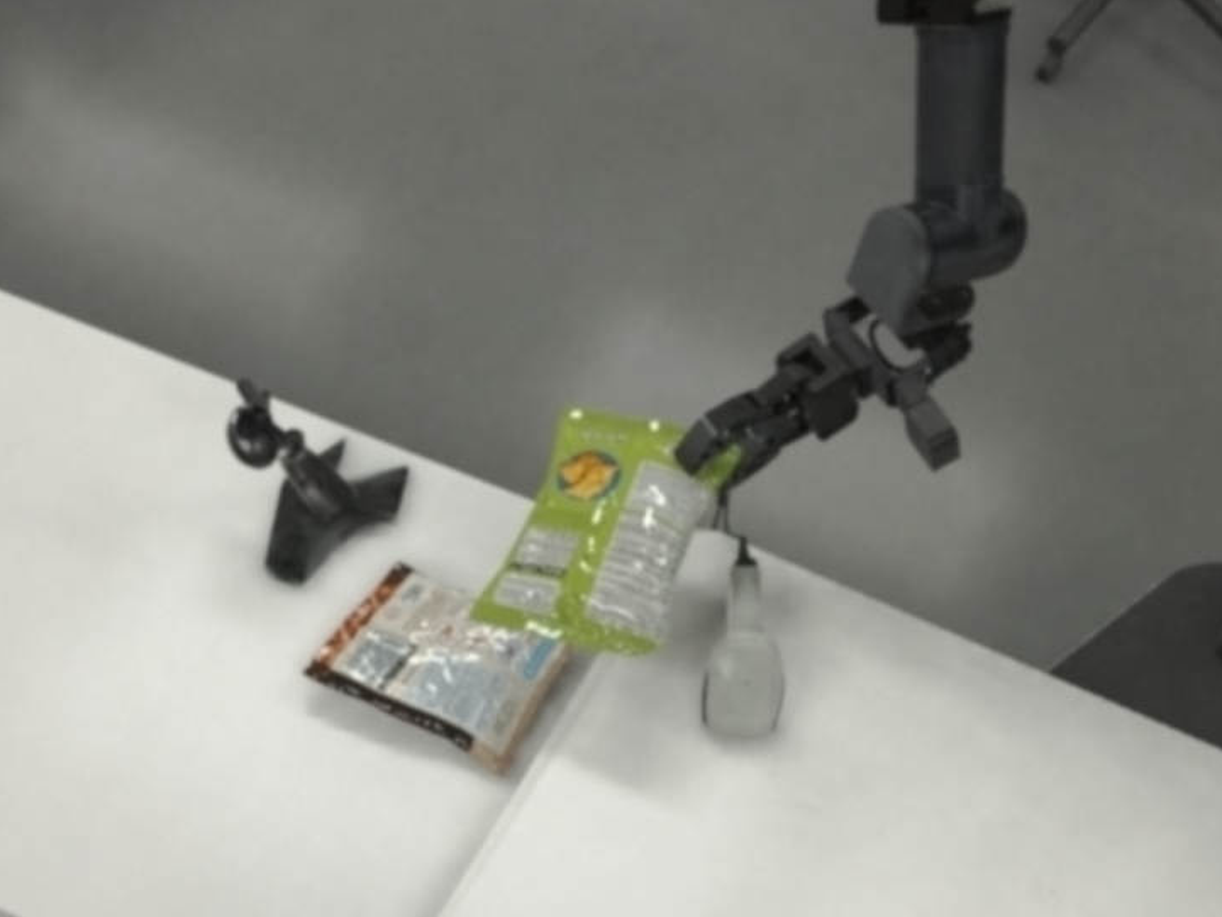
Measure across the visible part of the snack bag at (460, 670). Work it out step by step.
Real span ≈ 19.4 cm
Edge pixels: (349, 614), (535, 708)
Span in pixels = √((535 - 349)² + (708 - 614)²) = 208 px
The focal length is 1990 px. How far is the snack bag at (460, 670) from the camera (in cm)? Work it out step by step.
Depth = focal length × real span / span in pixels = 1990 × 19.4 / 208 = 185.6 cm
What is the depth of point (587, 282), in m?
3.14
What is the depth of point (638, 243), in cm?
320.6
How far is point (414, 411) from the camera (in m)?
2.95
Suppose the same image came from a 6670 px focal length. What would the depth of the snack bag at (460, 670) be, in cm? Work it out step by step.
Depth = focal length × real span / span in pixels = 6670 × 19.4 / 208 = 622.1 cm
